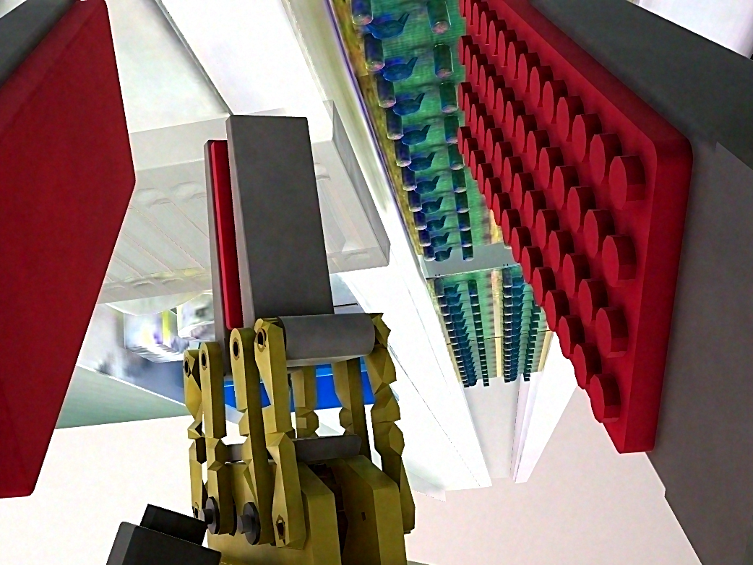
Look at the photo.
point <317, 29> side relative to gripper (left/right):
Right
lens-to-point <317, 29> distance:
12 inches
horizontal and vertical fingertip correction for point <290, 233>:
0 inches to the right, then 3 inches down
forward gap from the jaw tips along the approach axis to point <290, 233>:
5 inches
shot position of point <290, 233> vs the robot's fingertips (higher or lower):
Lower
